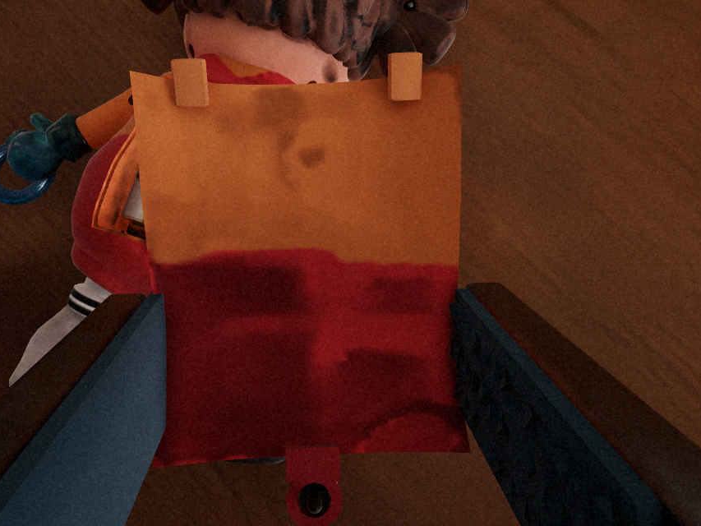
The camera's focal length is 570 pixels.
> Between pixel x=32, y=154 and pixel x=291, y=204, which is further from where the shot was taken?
Pixel x=32, y=154
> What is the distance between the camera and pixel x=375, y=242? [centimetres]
9.3 cm
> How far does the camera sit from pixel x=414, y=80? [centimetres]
8.5 cm
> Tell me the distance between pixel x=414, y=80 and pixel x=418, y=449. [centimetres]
5.7 cm
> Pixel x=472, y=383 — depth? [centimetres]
8.1 cm
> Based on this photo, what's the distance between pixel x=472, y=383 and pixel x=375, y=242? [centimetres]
2.7 cm
